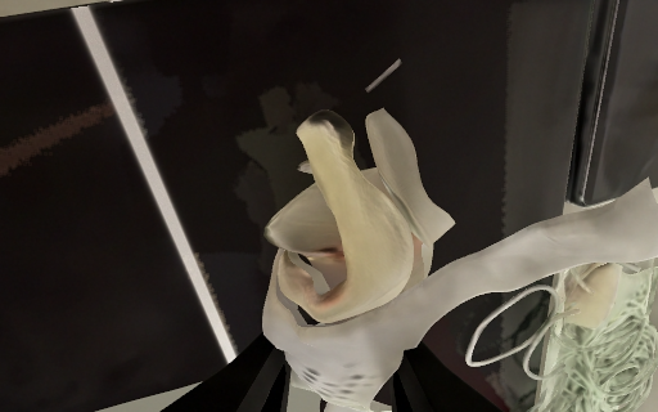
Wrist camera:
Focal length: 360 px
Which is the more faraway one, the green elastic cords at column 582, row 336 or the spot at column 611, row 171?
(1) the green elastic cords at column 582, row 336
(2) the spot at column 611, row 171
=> 1
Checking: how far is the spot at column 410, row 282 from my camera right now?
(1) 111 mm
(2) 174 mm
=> 1
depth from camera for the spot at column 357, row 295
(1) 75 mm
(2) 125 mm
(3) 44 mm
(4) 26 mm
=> 1
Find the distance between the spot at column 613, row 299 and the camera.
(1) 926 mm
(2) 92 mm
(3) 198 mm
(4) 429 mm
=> 3
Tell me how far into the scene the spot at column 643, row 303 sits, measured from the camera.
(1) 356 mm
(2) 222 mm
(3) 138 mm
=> 2
